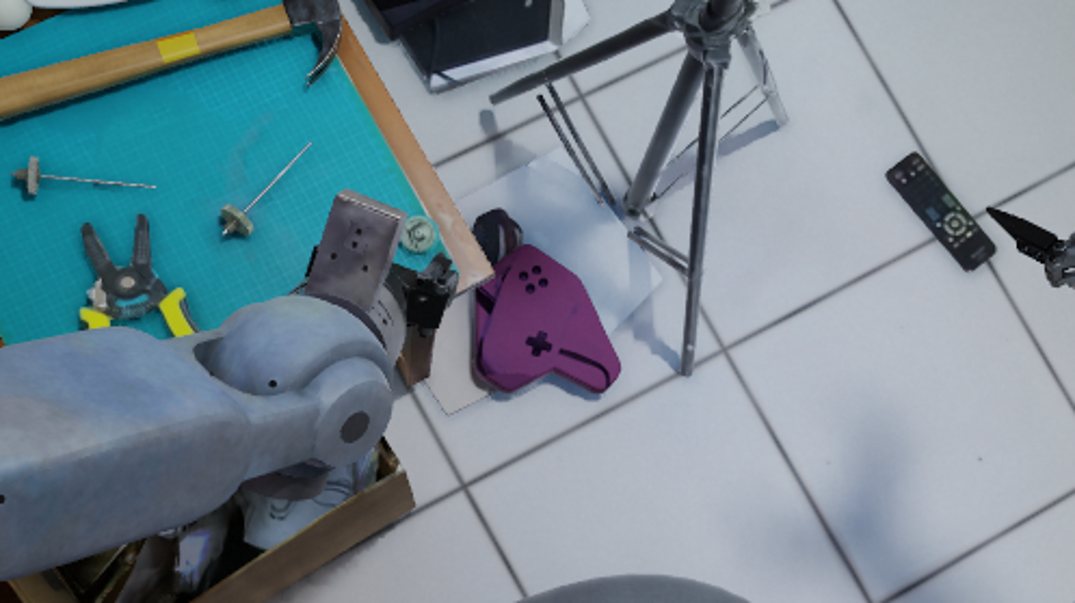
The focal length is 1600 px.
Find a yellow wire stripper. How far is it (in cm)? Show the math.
Position in the image: (109, 295)
Opposite edges: (140, 214), (140, 317)
Span in the image = 317 − 214 = 103 px
Actual span ≈ 7.6 cm
Depth = focal length × actual span ÷ span in the image = 1600 × 7.6 ÷ 103 = 118.1 cm
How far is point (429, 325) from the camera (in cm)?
104.6
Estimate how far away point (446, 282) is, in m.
1.051
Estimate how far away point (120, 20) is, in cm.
117.3
